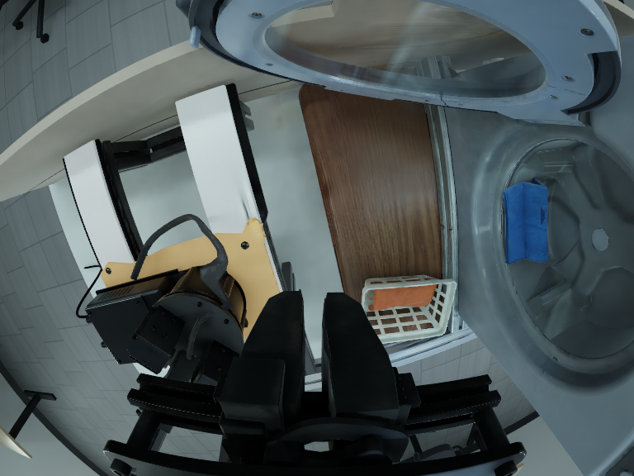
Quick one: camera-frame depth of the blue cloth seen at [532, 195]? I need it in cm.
27 centimeters
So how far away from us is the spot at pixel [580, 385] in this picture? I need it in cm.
17 centimeters
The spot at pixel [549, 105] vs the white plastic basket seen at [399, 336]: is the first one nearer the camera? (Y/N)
Y
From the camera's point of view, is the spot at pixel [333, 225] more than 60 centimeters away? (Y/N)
N
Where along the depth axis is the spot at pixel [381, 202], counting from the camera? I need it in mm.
401 millimeters
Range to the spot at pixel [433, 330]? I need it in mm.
422 millimeters
